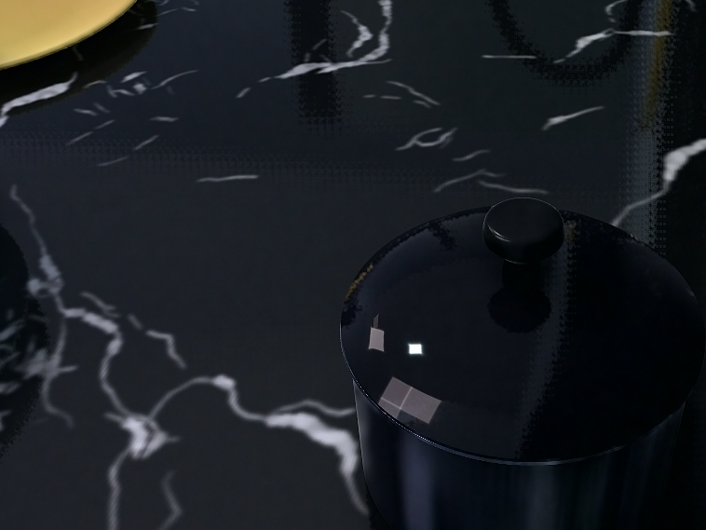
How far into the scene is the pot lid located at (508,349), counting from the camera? I'd say 26.2 cm.
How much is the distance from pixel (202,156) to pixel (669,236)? That's roughly 24.0 cm.
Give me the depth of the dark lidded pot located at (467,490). Close to 26.8 cm.
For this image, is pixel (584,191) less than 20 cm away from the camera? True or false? False
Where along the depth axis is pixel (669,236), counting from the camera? About 42.3 cm.
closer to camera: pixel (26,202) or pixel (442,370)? Pixel (442,370) is the nearer one.
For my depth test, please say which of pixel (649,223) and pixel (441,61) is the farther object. That would be pixel (441,61).
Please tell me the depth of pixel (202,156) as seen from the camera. It's about 50.2 cm away.
